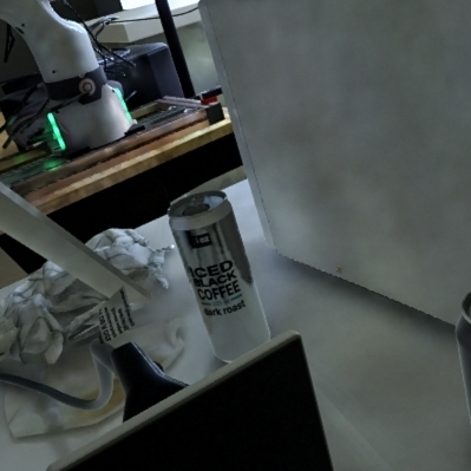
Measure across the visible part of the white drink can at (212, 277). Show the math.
True span ≈ 5.6 cm
Edge pixels: (190, 285), (250, 265)
Apparent span = √((250 - 190)² + (285 - 265)²) = 63 px
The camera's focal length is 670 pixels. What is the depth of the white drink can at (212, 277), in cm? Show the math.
Depth = focal length · true span / apparent span = 670 · 5.6 / 63 = 59.6 cm
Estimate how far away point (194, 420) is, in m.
0.167
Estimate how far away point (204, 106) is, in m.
1.460
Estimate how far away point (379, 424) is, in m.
0.510
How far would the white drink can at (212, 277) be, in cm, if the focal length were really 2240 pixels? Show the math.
Depth = focal length · true span / apparent span = 2240 · 5.6 / 63 = 199.1 cm
